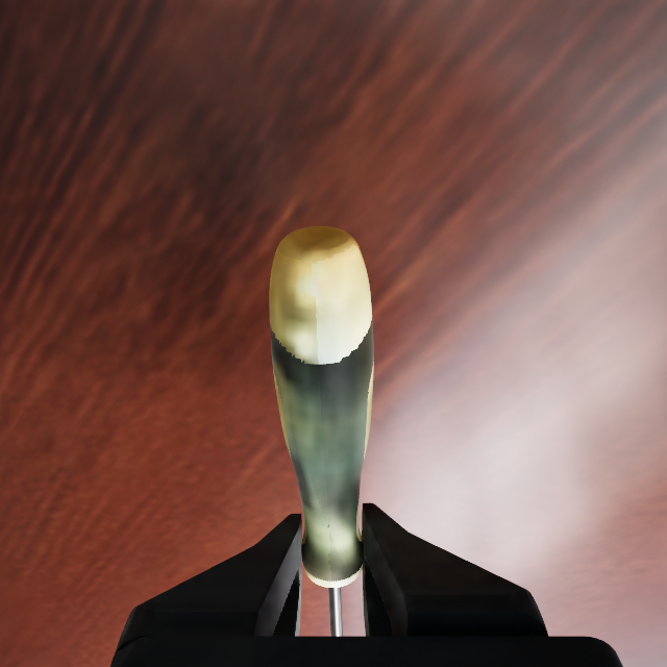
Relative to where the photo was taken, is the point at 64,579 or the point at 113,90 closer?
the point at 113,90

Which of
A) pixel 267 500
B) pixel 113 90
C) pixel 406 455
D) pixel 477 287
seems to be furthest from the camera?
pixel 267 500

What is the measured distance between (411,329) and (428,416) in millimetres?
34

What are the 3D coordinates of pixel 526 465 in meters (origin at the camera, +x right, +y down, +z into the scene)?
(0.061, 0.042, 0.231)

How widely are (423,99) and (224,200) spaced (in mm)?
55

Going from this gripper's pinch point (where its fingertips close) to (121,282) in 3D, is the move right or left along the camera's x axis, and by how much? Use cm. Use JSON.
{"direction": "left", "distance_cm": 5.8}

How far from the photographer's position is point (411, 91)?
0.527 feet

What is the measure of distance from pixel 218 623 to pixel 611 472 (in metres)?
0.162

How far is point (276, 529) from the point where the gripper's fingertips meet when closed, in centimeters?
2.6

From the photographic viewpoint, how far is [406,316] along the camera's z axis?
0.199m

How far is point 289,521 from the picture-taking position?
17.0 centimetres

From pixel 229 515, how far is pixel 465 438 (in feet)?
0.302

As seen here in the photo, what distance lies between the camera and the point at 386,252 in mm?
187

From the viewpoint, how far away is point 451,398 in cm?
21.6

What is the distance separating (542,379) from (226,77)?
0.386 feet

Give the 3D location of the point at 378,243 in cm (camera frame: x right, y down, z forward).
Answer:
(1.1, -2.3, 18.6)

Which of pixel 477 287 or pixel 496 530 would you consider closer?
pixel 477 287

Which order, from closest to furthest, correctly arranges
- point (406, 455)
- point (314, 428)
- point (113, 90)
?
1. point (314, 428)
2. point (113, 90)
3. point (406, 455)

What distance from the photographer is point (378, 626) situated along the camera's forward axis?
158mm

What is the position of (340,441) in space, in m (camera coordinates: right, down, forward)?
(0.001, 0.022, 0.148)

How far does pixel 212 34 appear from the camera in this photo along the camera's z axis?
157 millimetres

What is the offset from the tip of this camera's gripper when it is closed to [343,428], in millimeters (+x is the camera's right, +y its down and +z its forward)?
(2, -30, -36)

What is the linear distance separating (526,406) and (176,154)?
12.1 cm

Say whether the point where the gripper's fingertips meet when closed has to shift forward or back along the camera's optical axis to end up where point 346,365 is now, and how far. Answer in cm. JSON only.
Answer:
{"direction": "back", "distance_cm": 4.3}

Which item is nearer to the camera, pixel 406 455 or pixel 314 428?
pixel 314 428

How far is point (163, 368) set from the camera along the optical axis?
22.0 centimetres

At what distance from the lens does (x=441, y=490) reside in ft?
0.796
